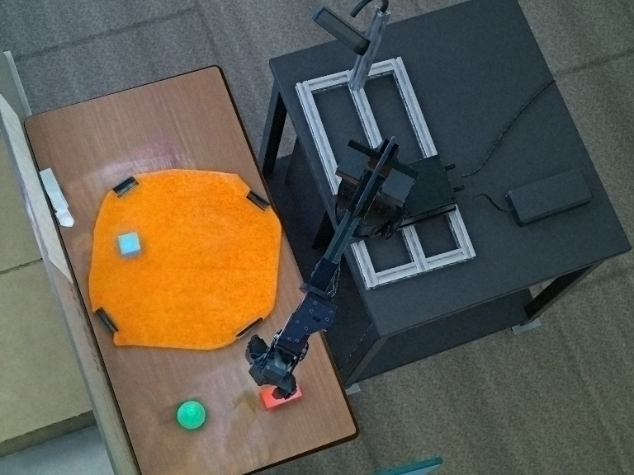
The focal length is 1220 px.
Length of the straight line joining the orange cloth @ (163, 287) and pixel (108, 331)?
~0.11 meters
How far from the camera would you say the blue cube block @ (130, 243) is?
~1.92 meters
distance the green pear @ (192, 417) and the blue cube block @ (130, 243)
~0.30 meters
Compute the norm of the vector from pixel (220, 417) to pixel (101, 144).
~0.49 meters
How far from the camera would you say pixel (156, 223) is?
~1.97 meters
What distance separates the green pear @ (192, 417) from the camera?
~1.83 meters
What's the distance from my viewpoint to the orange cloth @ (163, 287)?
~1.93 meters
